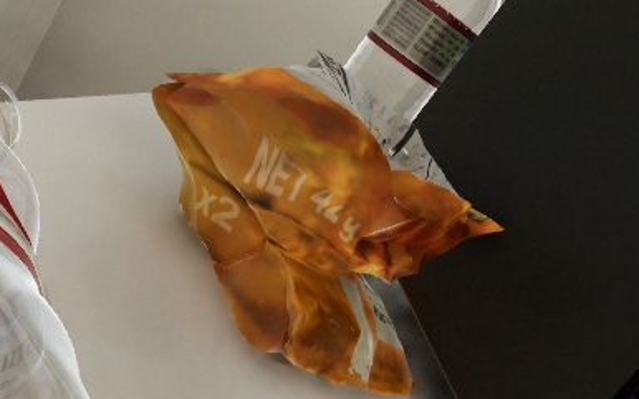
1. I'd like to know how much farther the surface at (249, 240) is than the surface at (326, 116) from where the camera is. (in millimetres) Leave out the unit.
39
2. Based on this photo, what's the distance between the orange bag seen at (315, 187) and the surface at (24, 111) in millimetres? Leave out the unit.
145
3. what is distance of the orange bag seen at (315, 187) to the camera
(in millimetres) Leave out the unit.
256
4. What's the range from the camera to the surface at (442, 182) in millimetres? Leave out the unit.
311
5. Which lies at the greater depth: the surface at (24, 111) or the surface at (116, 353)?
surface at (24, 111)
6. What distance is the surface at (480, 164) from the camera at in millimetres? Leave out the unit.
339
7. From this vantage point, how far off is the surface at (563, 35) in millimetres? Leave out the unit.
331
